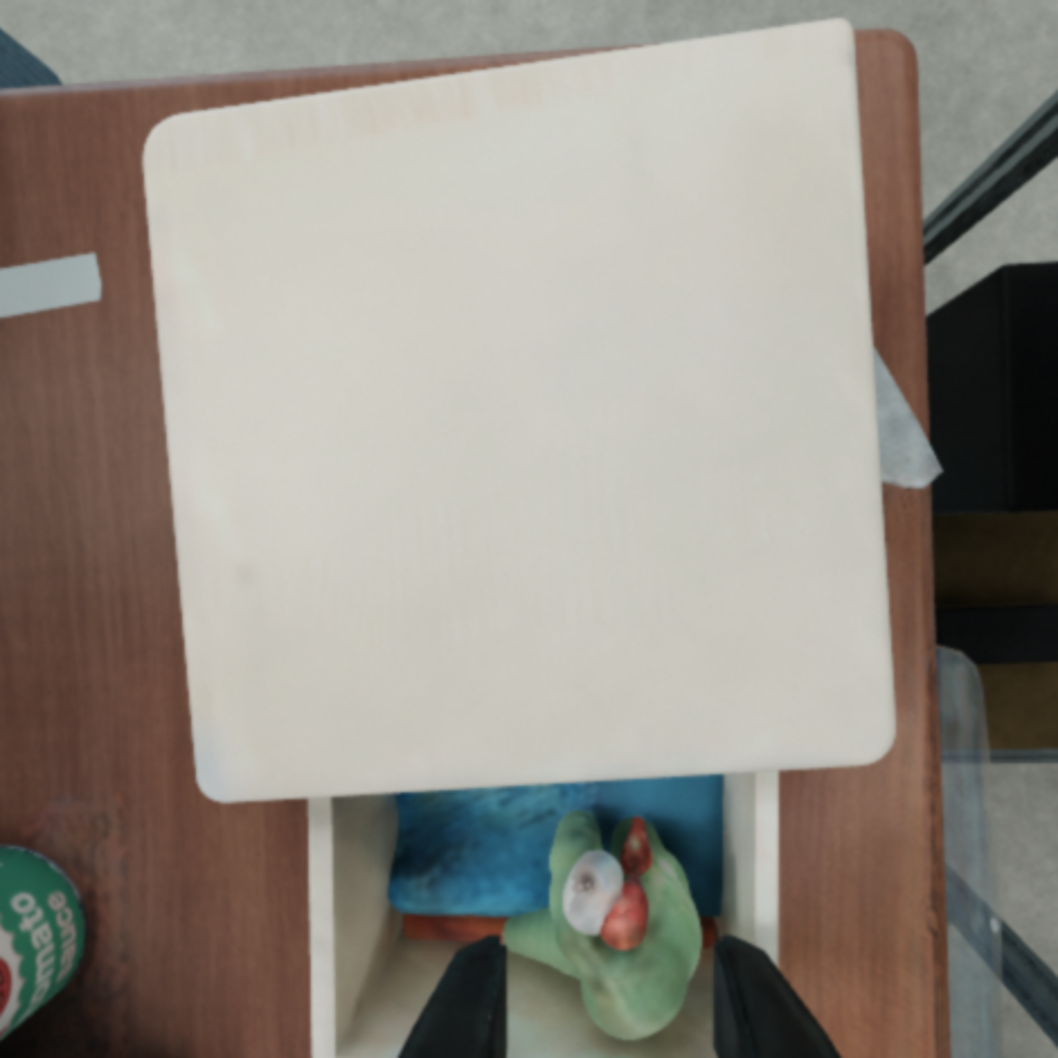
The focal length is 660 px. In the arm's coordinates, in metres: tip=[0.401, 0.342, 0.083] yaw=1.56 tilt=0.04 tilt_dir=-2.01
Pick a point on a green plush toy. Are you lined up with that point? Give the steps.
Green plush toy: at (638, 892)
Where the gripper would land: (610, 872)
Error right in the picture ≈ 0.007 m
Error up in the picture ≈ 0.015 m (measured parallel to the ground, though from here the point appears below the landing spot)
Picture right, in the arm's axes = (cos(yaw), sin(yaw)) = (cos(1.56), sin(1.56)) = (0.011, 1.000)
Picture up, in the arm's axes = (-sin(yaw), cos(yaw)) = (-1.000, 0.011)
Move = error right · picture right + error up · picture up = 0.007 · (0.011, 1.000) + 0.015 · (-1.000, 0.011) = (-0.015, 0.007) m
Goal = tip + move = (0.401, 0.342) + (-0.015, 0.007) = (0.386, 0.349) m
Distance to move = √((-0.015)² + 0.007²) = 0.017 m
Lined up (within 0.02 m)? 0.017 < 0.02, so yes
